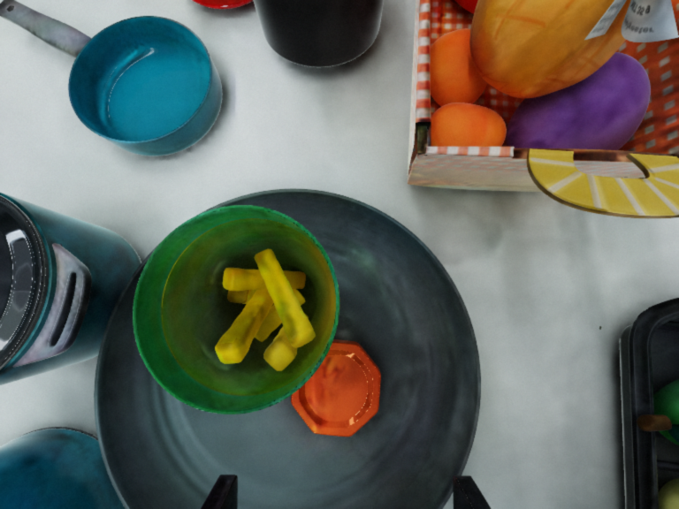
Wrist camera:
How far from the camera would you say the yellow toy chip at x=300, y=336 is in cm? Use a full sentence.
Looking through the camera, the yellow toy chip at x=300, y=336 is about 12.0cm away.
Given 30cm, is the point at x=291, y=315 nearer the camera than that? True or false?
True
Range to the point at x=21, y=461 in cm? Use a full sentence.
In this image, the depth of the point at x=21, y=461 is roughly 17.2cm.
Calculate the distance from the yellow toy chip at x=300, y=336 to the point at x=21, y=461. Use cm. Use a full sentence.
The actual distance between the yellow toy chip at x=300, y=336 and the point at x=21, y=461 is close to 21.0cm.
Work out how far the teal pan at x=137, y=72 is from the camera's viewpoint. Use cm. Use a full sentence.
The teal pan at x=137, y=72 lies at roughly 25.1cm from the camera.
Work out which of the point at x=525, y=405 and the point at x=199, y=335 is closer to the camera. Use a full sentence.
Out of the point at x=525, y=405 and the point at x=199, y=335, closest to the camera is the point at x=199, y=335.
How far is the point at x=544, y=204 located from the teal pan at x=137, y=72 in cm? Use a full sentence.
The 3D distance between the point at x=544, y=204 and the teal pan at x=137, y=72 comes to 38.0cm.
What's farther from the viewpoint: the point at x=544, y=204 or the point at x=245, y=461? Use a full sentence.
Ranking the point at x=544, y=204 and the point at x=245, y=461 by depth, the farther comes out as the point at x=544, y=204.
